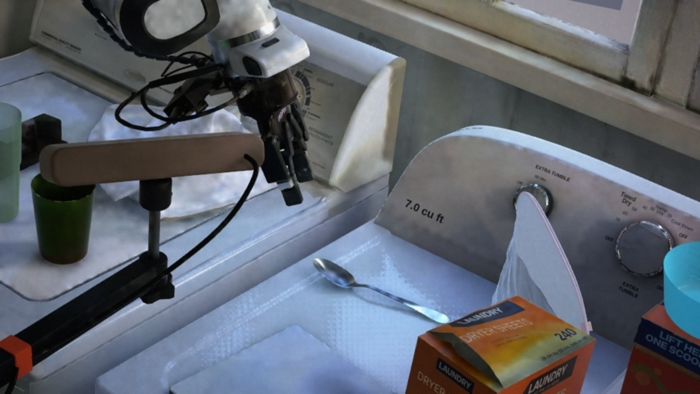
Question: Length of the straight line joining the spot at pixel (275, 146) and the metal spoon @ (330, 271)?
Answer: ~0.21 metres

Question: camera to the spot at pixel (275, 146) distance pls
Answer: ~1.35 metres

Question: What depth does the camera see the metal spoon @ (330, 271) at?
Answer: ~1.48 metres

Question: I'd like the distance from the camera to the spot at pixel (159, 323).
Answer: ~1.42 metres

Question: Does the spot at pixel (299, 316) lie beyond 0.8 metres of the camera? Yes or no?
Answer: yes

Question: Estimate the distance from the camera to the spot at pixel (531, 87).
Answer: ~1.74 metres

